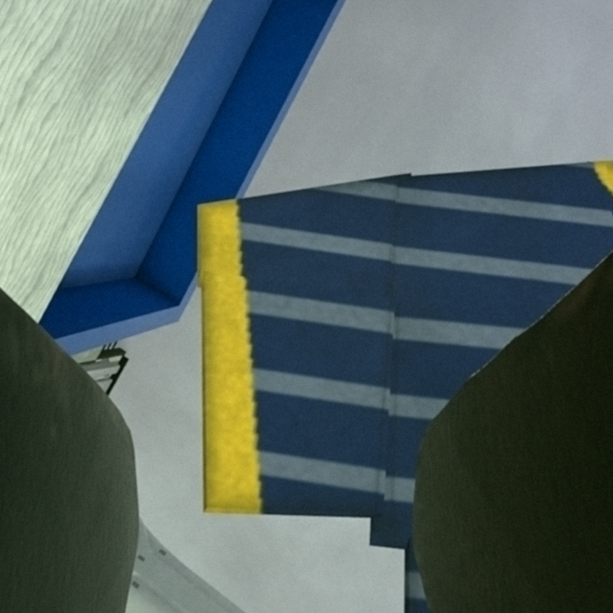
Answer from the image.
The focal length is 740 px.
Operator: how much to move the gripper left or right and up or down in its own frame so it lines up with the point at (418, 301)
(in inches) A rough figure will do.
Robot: Move the gripper 2in right and 2in down.
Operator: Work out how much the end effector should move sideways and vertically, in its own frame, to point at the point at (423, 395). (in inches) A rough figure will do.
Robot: You'd move 2in right and 3in down.
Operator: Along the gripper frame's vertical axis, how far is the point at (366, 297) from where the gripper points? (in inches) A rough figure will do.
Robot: Go 2in down.
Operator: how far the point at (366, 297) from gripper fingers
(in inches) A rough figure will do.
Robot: About 7in straight-line.
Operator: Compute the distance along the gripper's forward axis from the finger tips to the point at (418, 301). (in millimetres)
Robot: Something like 165mm.
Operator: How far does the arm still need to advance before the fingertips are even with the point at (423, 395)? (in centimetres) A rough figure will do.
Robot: Around 14cm to go.
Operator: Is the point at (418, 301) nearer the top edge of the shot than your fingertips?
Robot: Yes.
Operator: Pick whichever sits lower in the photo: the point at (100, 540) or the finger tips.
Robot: In the photo, the point at (100, 540) appears lower than the finger tips.
